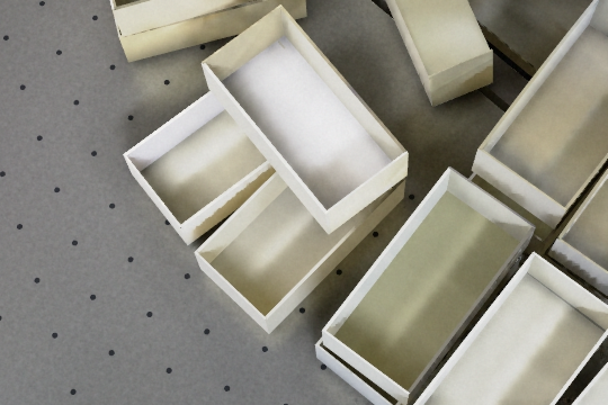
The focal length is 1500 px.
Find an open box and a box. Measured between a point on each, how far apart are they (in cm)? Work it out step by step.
Open box: at (551, 342), depth ≈ 111.1 cm
Box: at (264, 92), depth ≈ 118.2 cm
Difference across the image ≈ 28.4 cm
Depth difference = 118.2 − 111.1 = 7.1 cm
Distance = √(difference across the image² + depth difference²) = √(28.4² + 7.1²) = 29.3 cm
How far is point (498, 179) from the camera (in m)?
1.124
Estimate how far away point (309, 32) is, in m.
1.252
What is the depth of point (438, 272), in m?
1.130
